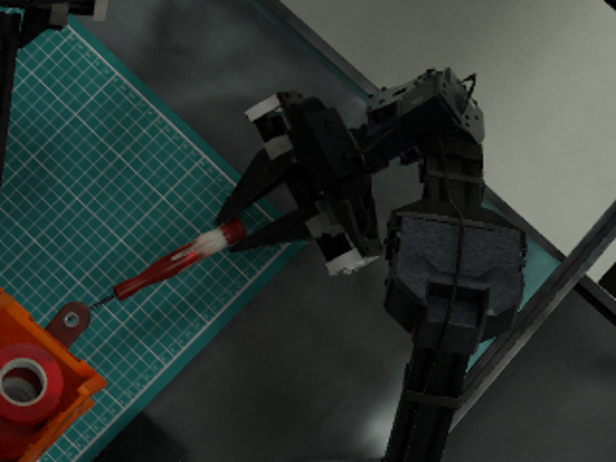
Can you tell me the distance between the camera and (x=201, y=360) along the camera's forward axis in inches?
156.81

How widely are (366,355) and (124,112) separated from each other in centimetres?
28.2

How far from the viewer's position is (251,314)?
13.112ft

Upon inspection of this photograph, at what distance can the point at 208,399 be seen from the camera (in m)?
3.977

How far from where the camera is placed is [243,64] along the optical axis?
13.279 ft

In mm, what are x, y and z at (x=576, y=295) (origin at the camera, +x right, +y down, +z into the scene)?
(221, 53, 4033)

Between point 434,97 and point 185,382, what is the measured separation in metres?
0.358

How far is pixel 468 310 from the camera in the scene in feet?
11.723

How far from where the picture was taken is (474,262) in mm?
3584

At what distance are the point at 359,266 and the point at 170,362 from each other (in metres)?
0.178

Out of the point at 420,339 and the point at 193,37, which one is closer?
the point at 420,339

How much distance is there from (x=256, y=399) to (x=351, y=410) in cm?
7.7

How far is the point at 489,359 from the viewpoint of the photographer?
3.985 metres

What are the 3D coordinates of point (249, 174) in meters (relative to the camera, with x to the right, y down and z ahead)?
(-0.047, -0.045, 3.923)

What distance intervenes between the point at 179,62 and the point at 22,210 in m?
0.183

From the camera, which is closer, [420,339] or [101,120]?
[420,339]

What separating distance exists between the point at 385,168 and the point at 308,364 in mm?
179

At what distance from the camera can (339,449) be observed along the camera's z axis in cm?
397.7

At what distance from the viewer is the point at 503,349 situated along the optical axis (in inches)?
157.27

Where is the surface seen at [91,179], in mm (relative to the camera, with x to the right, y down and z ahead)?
(-177, -42, 4006)
